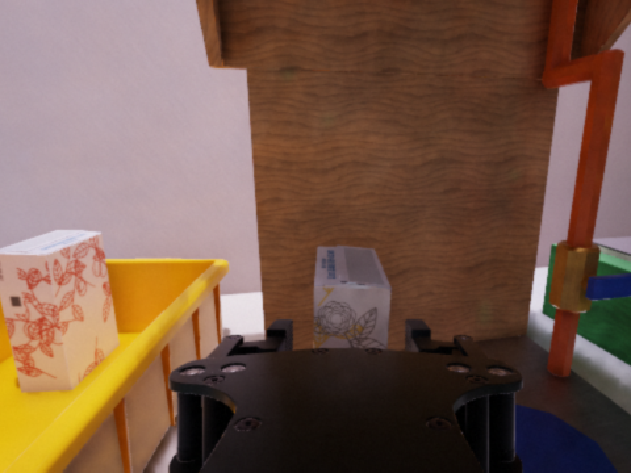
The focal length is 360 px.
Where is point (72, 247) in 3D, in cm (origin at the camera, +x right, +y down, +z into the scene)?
(-16.8, 0.8, 27.3)

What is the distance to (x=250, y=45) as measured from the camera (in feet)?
0.716

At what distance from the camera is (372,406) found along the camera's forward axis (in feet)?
0.241

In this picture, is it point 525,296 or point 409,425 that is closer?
point 409,425

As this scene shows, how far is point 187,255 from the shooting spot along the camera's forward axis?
0.422 m

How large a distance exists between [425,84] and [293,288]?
165mm

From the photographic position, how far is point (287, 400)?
0.078 m

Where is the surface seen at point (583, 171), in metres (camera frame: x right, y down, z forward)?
(0.164, -0.040, 0.205)

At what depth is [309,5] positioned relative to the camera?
21.6cm

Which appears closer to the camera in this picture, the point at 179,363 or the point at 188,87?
the point at 179,363

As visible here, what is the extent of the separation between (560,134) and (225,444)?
21.03 inches

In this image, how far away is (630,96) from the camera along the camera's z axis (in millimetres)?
441

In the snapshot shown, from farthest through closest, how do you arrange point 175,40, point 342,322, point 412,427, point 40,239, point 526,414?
1. point 175,40
2. point 40,239
3. point 526,414
4. point 342,322
5. point 412,427

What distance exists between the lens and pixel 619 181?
18.47 inches

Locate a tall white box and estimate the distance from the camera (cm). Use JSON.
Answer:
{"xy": [342, 273], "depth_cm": 16.9}

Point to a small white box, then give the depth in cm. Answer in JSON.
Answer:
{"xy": [33, 276], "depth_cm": 25.2}

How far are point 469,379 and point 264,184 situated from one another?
182mm

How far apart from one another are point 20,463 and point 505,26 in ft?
1.062

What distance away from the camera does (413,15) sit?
0.731ft
